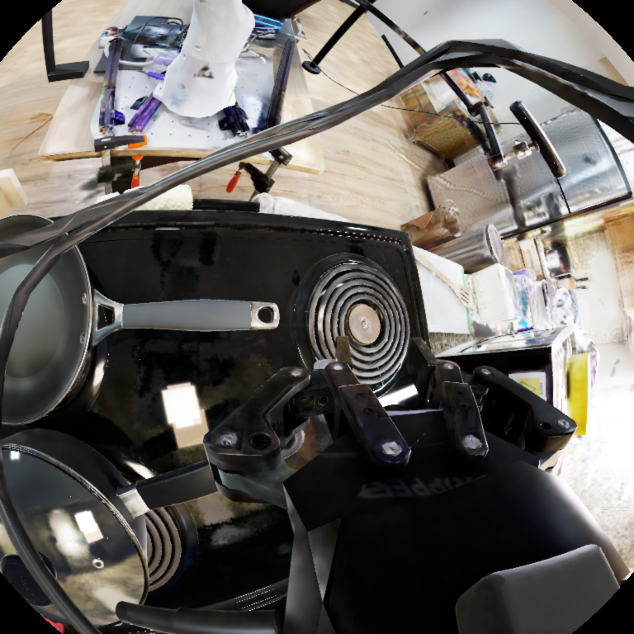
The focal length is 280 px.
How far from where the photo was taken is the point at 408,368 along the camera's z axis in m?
0.166

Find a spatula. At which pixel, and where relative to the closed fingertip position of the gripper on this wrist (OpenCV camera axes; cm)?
(458, 293), offset (34.3, -8.4, 51.5)

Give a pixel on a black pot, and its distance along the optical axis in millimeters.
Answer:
(201, 477), 196 millimeters

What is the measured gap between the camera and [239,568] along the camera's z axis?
26.9cm

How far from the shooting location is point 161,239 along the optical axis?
296 mm

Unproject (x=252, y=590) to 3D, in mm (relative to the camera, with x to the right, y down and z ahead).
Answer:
(-96, 406, 266)

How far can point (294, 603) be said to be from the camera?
0.122 ft

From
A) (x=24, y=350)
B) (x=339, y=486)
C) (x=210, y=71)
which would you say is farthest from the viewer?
(x=210, y=71)

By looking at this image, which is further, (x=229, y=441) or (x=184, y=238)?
(x=184, y=238)

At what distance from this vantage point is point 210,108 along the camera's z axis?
1.418 feet

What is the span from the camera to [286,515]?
0.322 metres

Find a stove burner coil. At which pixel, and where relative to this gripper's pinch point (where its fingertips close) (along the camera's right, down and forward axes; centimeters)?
(363, 324), offset (3.4, -1.0, 25.4)

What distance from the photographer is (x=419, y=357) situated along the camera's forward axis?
145mm

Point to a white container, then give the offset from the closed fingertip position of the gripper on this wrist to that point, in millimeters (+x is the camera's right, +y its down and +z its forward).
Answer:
(499, 285), offset (501, -114, 530)

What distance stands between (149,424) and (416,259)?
0.594 m

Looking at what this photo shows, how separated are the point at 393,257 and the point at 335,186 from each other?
1.404 m

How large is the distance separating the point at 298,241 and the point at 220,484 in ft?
1.181

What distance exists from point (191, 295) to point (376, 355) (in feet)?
0.918

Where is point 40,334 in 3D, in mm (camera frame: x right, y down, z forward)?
(-290, 19, 192)

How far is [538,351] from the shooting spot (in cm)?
36.7

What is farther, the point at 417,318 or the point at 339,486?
the point at 417,318

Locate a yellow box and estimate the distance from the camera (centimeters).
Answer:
[574, 367], 41.8 centimeters
